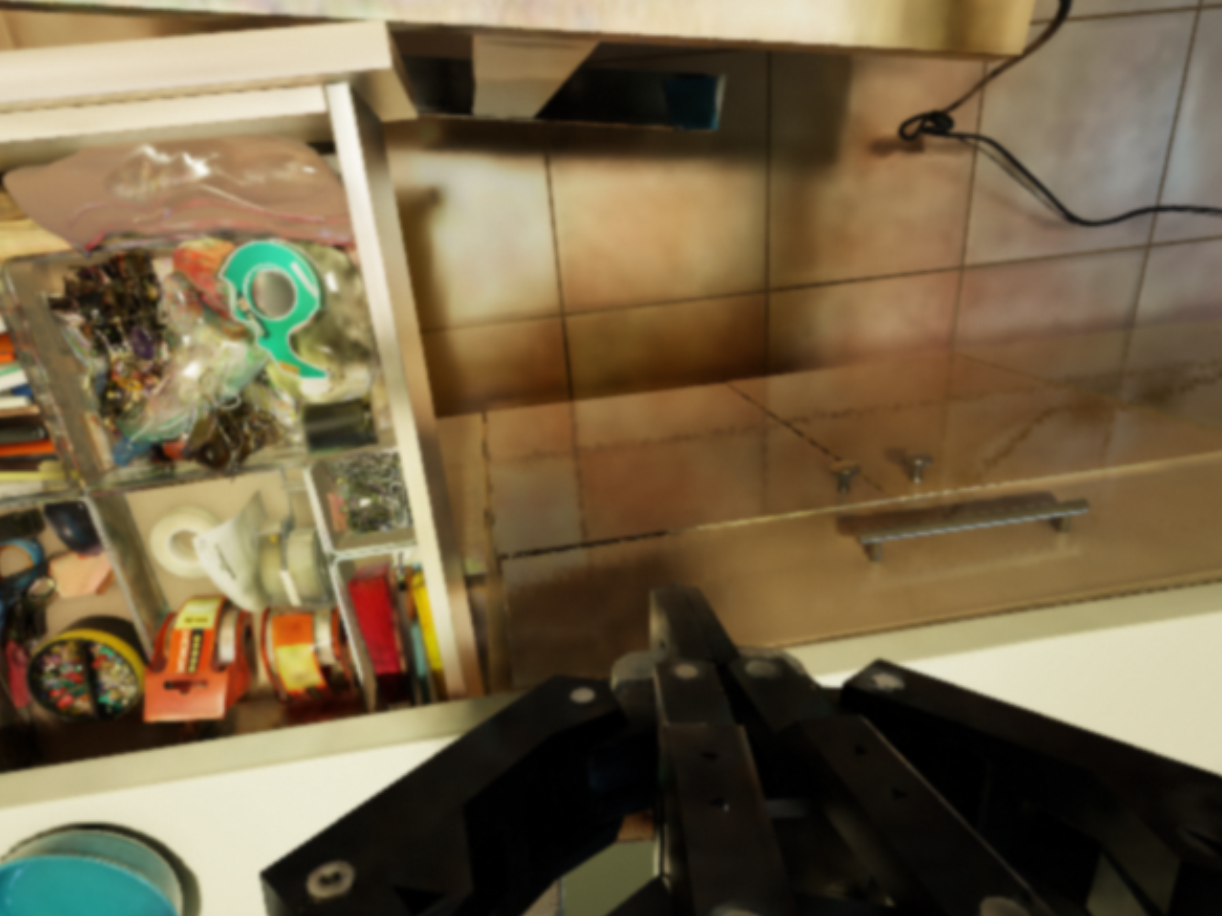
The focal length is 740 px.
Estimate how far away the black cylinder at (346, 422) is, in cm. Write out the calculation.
Actual size ≈ 5.5 cm
Edges: (299, 433), (377, 416)
Apparent size = √((377 − 299)² + (433 − 416)²) = 80 px
Depth = focal length × actual size / apparent size = 740 × 5.5 / 80 = 50.9 cm
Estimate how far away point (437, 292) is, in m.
1.218
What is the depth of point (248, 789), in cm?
45.2
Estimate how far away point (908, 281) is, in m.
1.316
